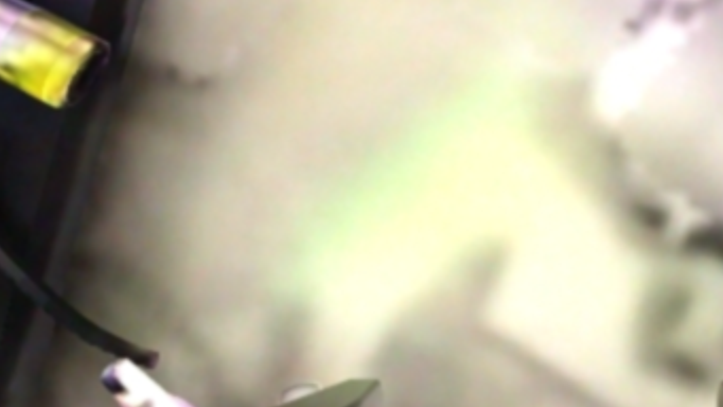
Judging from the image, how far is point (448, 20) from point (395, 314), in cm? around 6.8 cm
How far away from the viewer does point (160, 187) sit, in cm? around 19.7 cm
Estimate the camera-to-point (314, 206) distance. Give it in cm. around 19.0 cm
